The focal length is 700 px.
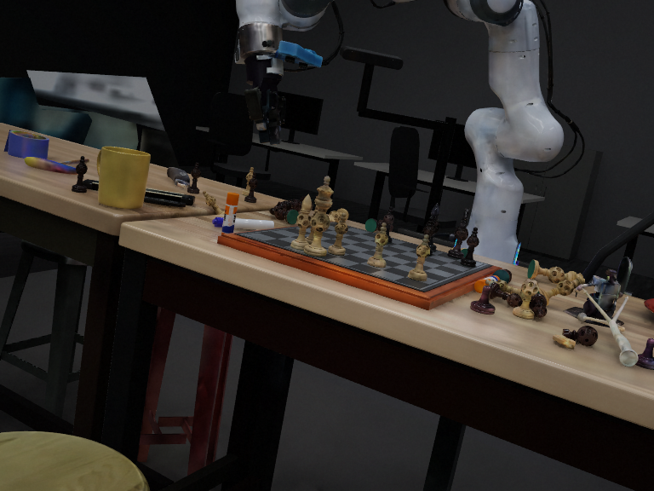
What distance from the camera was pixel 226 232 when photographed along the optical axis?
1.181 metres

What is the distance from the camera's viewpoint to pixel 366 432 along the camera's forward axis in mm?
2736

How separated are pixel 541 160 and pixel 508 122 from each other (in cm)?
11.2

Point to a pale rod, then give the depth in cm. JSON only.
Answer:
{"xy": [628, 353], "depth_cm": 88.6}

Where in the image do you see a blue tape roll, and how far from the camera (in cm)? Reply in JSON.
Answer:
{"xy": [37, 147], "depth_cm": 166.0}

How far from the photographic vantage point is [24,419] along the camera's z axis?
1882mm

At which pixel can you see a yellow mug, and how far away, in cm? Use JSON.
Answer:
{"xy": [121, 179], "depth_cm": 125.7}

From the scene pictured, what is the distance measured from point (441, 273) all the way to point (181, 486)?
892 millimetres

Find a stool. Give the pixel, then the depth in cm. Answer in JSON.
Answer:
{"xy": [55, 380], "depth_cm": 228.1}

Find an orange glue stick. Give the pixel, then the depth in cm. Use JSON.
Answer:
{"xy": [232, 215], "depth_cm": 117.6}

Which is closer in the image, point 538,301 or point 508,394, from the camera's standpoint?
point 508,394

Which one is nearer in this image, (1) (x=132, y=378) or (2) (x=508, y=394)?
(2) (x=508, y=394)

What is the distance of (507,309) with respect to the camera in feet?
3.523

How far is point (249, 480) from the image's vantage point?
5.723ft

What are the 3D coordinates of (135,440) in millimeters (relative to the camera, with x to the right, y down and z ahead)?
(-346, 352, 1272)

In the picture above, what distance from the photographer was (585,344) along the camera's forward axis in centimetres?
94.5

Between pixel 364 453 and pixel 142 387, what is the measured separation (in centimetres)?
150.2

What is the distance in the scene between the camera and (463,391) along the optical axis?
92.2 cm

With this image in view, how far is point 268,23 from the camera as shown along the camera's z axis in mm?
1377

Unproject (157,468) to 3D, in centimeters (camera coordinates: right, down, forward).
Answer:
(-55.0, 72.1, 227.8)

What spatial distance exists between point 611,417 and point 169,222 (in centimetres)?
77.8

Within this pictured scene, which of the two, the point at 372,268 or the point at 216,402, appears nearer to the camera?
the point at 372,268
